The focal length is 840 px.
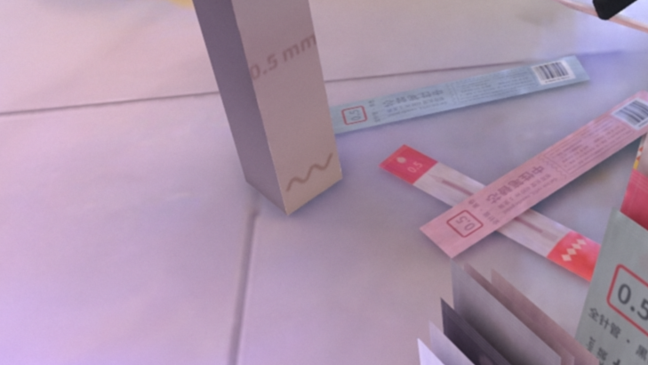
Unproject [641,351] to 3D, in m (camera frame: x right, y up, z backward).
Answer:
(0.083, -0.044, -0.220)

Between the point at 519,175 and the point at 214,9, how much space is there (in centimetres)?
19.0

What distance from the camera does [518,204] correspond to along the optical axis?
1.484 feet

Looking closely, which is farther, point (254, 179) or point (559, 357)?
point (254, 179)

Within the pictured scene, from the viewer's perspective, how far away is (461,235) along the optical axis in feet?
1.458

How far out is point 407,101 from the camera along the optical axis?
0.536 meters

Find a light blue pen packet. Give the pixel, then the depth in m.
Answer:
[523,85], 0.531 m

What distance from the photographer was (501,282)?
0.191m

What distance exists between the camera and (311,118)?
0.458 metres

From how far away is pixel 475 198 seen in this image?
46.1 centimetres

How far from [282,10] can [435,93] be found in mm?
161

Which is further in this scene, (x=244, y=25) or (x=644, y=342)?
(x=244, y=25)

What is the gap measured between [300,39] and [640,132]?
8.05 inches

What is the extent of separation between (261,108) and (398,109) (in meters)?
0.129

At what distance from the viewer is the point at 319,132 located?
0.466 metres

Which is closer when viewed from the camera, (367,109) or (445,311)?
(445,311)

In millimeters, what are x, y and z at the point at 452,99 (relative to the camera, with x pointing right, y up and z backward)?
(81, 53, -532)

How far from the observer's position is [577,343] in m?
0.174

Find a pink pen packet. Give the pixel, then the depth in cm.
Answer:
(508, 198), 45.5 cm
